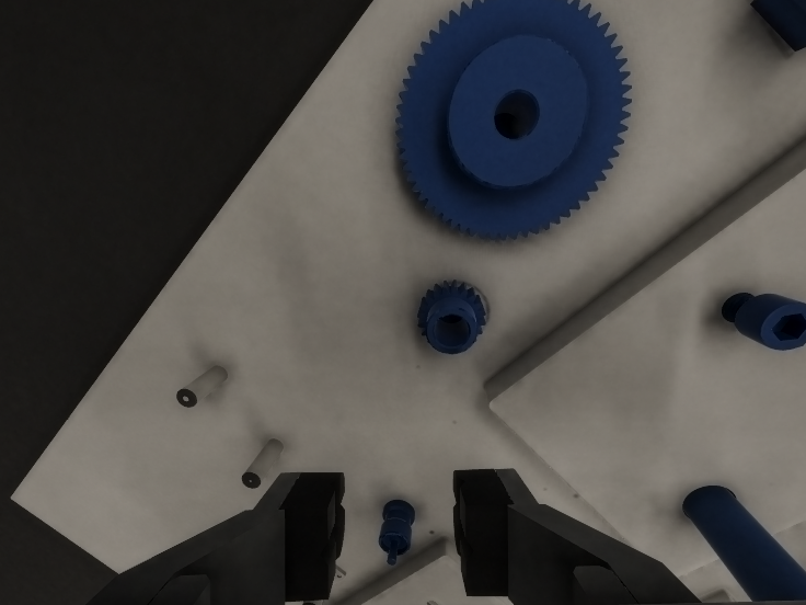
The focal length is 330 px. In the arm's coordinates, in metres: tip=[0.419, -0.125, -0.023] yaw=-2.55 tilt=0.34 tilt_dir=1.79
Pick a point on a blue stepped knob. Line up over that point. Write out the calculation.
Blue stepped knob: at (394, 540)
Going straight down, the gripper lands at: (417, 388)
Gap right in the picture ≈ -0.009 m
Gap up in the picture ≈ -0.063 m
Picture right, in the arm's axes = (cos(yaw), sin(yaw)) = (cos(-2.55), sin(-2.55)) = (-0.830, -0.558)
Picture up, in the arm's axes = (-sin(yaw), cos(yaw)) = (0.558, -0.830)
Move = gap right × picture right + gap up × picture up = -0.009 × (-0.830, -0.558) + (-0.063) × (0.558, -0.830) = (-0.028, 0.057) m
New position = tip + move = (0.419, -0.125) + (-0.028, 0.057) = (0.391, -0.068) m
Distance to move = √((-0.028)² + 0.057²) = 0.064 m
Lined up already (within 0.02 m)? 0.064 ≥ 0.02, so no
